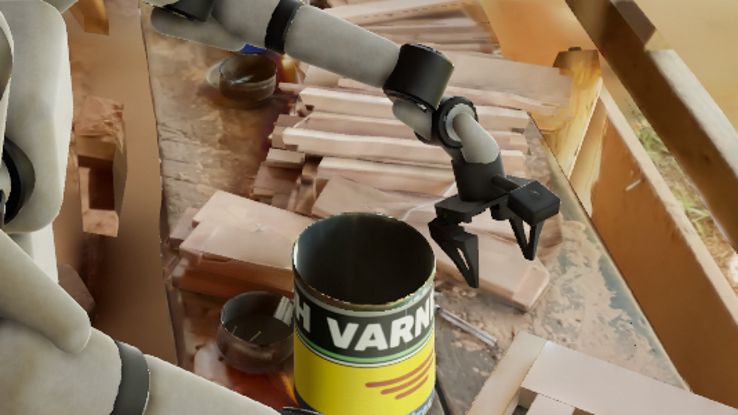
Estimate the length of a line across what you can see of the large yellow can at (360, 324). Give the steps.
Real span ≈ 15.3 cm
Edge pixels: (294, 324), (434, 324)
Span in pixels = 434 - 294 = 140 px
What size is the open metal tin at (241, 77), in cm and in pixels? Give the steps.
Real span ≈ 8.7 cm
Edge pixels: (219, 77), (275, 77)
Span in pixels = 275 - 219 = 56 px
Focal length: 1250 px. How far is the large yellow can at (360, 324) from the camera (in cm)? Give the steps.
Depth = focal length · real span / span in pixels = 1250 · 15.3 / 140 = 136.6 cm
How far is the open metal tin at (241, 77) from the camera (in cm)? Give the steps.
Depth = focal length · real span / span in pixels = 1250 · 8.7 / 56 = 194.2 cm
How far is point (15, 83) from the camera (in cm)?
95.8
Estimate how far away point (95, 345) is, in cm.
67.2
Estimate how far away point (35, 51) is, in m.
1.003
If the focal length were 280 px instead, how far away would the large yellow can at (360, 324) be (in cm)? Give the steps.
Depth = focal length · real span / span in pixels = 280 · 15.3 / 140 = 30.6 cm
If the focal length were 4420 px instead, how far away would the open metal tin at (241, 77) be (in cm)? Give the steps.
Depth = focal length · real span / span in pixels = 4420 · 8.7 / 56 = 686.7 cm
